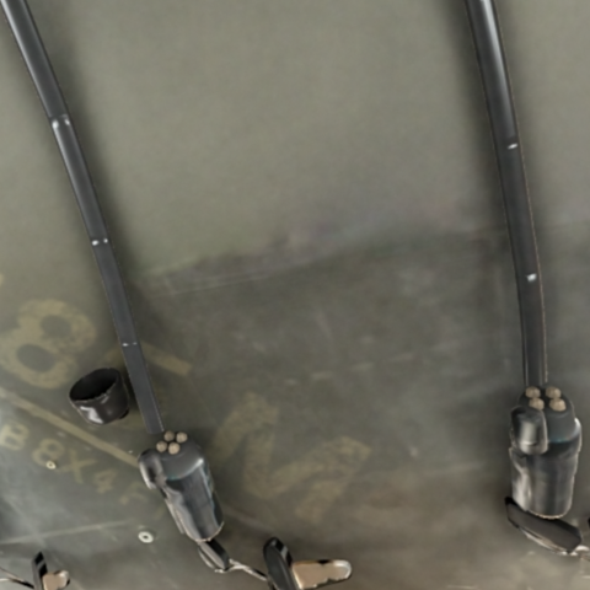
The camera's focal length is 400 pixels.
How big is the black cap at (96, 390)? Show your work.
True size ~ 2.2 cm
Opposite edges: (90, 372), (108, 424)
Size in the image = sqrt((108 - 90)**2 + (424 - 372)**2) = 55 px
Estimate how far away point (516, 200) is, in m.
0.112
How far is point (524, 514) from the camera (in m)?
0.155
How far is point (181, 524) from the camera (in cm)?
17.0
